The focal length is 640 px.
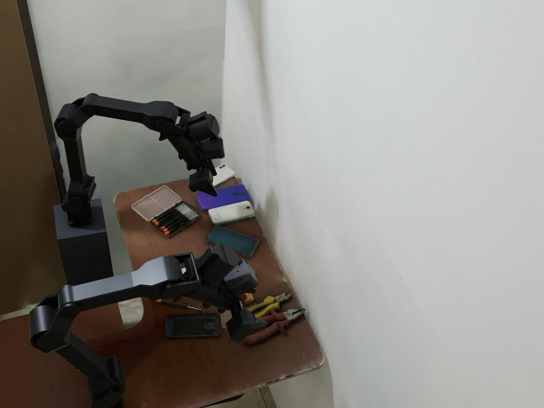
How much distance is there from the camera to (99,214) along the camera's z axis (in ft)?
6.310

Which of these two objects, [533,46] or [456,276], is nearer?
[533,46]

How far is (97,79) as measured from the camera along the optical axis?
1892mm

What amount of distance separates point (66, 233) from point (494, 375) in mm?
1307

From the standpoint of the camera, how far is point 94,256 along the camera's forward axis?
1.940 metres

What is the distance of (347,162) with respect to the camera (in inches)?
51.30

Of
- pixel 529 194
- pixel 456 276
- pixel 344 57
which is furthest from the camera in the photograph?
pixel 344 57

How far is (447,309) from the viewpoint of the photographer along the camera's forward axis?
1.046 meters

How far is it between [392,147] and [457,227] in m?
0.205

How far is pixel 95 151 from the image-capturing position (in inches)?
81.73

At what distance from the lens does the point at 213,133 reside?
1599 mm

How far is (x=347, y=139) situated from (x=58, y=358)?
2.944ft

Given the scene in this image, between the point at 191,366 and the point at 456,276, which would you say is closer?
the point at 456,276

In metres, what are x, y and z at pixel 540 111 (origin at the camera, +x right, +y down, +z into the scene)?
(0.318, -0.110, 0.761)

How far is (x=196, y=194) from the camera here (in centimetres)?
201.4

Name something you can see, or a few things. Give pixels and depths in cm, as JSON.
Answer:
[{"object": "phone back cover", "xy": [176, 322], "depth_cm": 167.6}, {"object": "red pliers", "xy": [288, 316], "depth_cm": 169.5}, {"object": "teal phone", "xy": [248, 243], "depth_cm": 187.3}, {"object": "yellow cutting pliers", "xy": [269, 300], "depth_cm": 173.0}, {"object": "white phone", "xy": [222, 212], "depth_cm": 195.1}, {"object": "blue purple phone", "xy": [225, 194], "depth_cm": 200.9}]

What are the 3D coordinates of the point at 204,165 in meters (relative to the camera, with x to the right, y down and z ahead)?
(-0.178, -0.101, 1.689)

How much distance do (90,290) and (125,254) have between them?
1.320 meters
